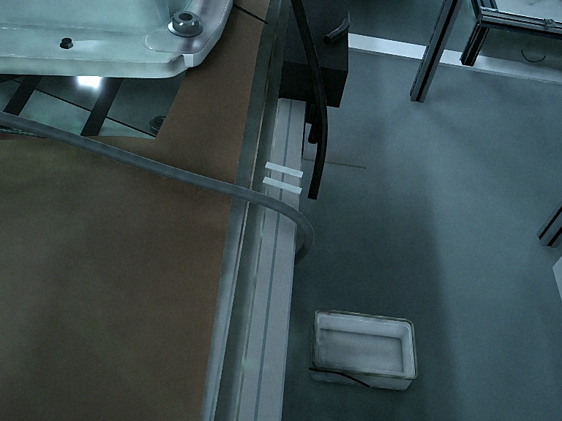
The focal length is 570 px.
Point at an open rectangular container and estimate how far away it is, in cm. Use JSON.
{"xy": [386, 365], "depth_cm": 104.3}
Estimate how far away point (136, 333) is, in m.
0.210
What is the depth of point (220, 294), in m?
0.229
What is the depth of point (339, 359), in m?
1.037
